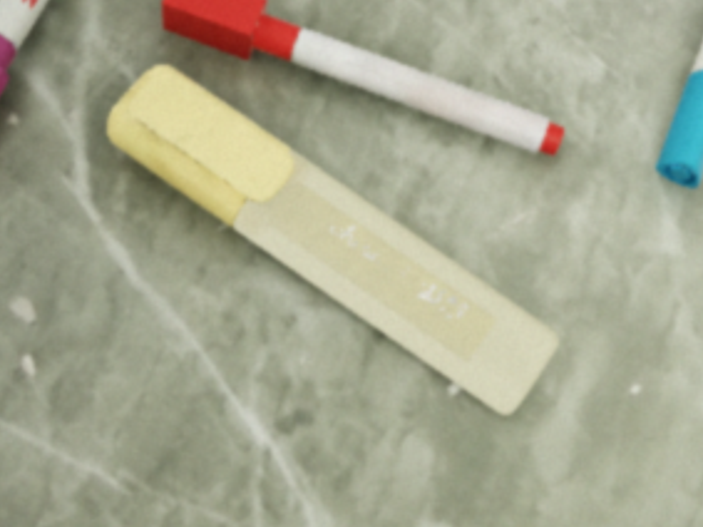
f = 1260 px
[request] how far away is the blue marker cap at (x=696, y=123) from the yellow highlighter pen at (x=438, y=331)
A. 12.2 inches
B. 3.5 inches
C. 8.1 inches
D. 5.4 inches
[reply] B
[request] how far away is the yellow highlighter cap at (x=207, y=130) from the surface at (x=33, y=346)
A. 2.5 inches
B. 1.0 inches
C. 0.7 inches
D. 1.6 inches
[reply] A
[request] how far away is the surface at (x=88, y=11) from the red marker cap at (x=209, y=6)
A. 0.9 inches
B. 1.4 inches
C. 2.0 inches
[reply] B
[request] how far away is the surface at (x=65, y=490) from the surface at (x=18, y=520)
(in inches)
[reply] 0.5 inches
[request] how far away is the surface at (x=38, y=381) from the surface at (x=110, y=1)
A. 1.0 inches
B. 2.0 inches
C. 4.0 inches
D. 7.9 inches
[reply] C
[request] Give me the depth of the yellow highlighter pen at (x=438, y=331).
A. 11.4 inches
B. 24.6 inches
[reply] A
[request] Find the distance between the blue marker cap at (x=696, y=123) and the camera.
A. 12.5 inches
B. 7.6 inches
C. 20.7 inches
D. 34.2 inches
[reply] A
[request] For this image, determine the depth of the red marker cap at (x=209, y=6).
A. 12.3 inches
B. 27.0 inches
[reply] A
